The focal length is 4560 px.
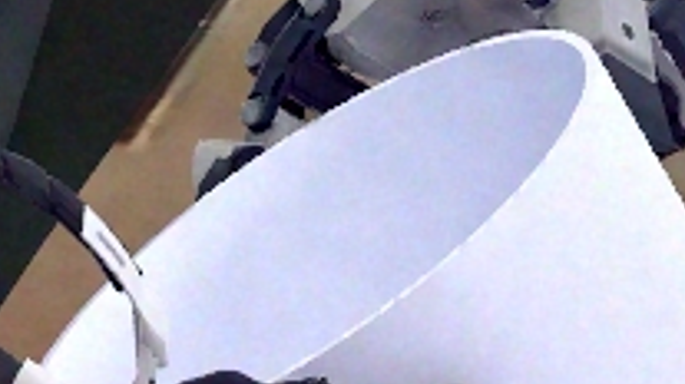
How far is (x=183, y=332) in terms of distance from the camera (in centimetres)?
117.3

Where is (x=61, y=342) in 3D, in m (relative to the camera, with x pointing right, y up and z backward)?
(-0.070, -0.038, -1.145)

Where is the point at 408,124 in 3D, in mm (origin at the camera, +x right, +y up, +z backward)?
(17, 17, -1172)

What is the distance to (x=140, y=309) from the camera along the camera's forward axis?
927 millimetres

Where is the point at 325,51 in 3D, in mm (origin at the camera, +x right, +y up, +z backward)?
(-4, 38, -1235)

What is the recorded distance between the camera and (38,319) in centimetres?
138.4

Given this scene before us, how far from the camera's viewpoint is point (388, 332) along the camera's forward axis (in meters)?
1.025

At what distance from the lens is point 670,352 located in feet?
3.488

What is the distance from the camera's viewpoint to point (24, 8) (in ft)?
9.656

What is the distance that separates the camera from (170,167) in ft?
4.787

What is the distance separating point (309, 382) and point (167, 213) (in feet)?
1.421

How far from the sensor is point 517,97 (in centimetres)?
115.2

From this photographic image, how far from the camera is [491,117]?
1.161 meters
